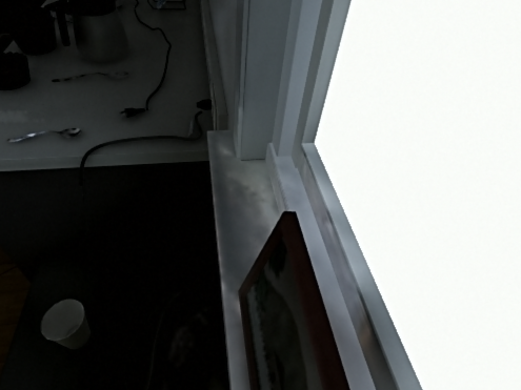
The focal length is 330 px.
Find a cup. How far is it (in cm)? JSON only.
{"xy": [71, 322], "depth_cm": 81.9}
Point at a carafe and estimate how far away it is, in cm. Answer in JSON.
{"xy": [98, 28], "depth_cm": 97.4}
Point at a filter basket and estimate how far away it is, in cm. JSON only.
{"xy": [40, 32], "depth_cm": 100.2}
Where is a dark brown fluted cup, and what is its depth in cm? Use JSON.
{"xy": [8, 66], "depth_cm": 94.4}
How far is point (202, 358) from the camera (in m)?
0.581
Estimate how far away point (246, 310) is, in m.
0.349
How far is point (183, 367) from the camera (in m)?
0.580
